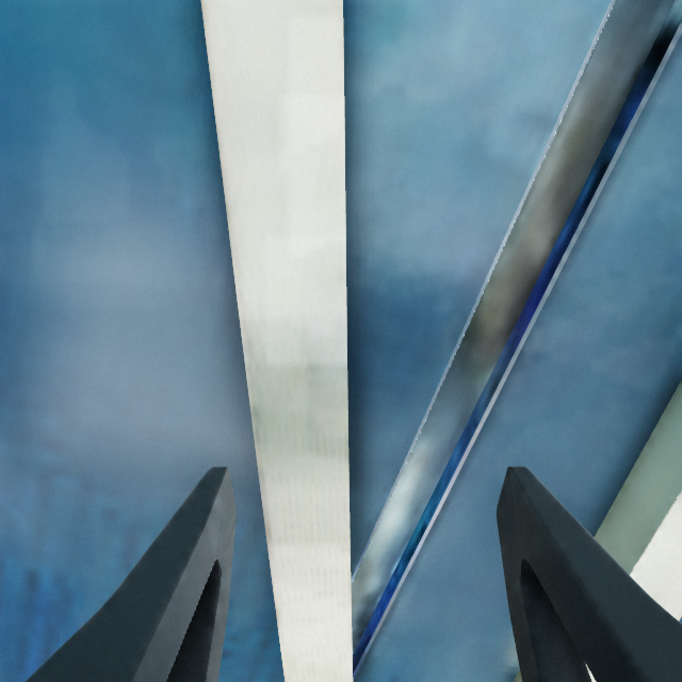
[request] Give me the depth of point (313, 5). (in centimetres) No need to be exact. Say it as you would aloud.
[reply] eight centimetres
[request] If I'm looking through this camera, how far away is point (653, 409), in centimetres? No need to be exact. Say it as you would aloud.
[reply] thirteen centimetres
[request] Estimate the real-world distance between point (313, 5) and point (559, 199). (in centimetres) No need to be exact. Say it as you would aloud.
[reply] six centimetres
